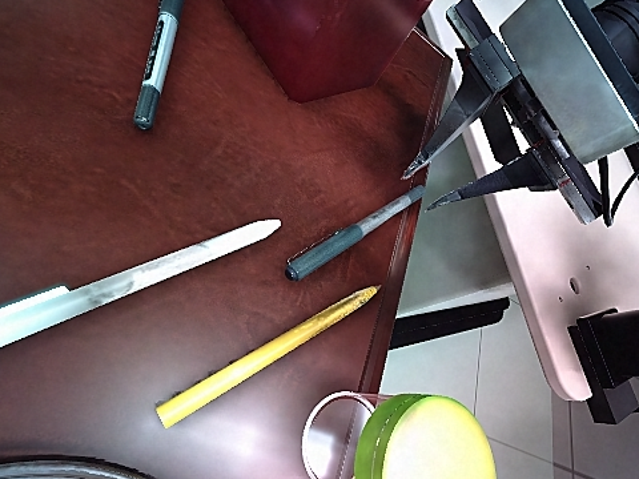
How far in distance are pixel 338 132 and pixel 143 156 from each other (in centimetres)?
13.0

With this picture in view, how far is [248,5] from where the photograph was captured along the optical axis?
0.733 feet

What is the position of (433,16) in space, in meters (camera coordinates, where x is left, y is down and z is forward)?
(-0.146, -0.276, 0.412)

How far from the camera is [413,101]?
299mm

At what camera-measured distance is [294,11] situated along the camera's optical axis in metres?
0.196

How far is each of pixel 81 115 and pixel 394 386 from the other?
98.9 centimetres

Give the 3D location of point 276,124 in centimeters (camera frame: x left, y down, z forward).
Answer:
(2.7, -7.5, 22.0)

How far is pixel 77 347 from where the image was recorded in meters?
0.132

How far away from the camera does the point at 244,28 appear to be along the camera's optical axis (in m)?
0.236

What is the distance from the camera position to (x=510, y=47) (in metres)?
0.135

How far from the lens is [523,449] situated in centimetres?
103.1

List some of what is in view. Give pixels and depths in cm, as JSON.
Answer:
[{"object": "yellow pencil", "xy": [300, 331], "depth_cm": 16.1}, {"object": "red box", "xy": [324, 49], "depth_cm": 19.8}, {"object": "white pen", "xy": [32, 312], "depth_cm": 12.4}, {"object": "small jar", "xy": [398, 459], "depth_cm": 8.7}]

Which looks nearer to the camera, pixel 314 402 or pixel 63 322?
pixel 63 322

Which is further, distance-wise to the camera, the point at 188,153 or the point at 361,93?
the point at 361,93

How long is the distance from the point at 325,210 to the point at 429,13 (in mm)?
362

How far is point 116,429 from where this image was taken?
0.411 feet

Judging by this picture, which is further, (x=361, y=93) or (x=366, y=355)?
(x=361, y=93)

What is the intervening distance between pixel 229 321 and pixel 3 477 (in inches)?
3.40
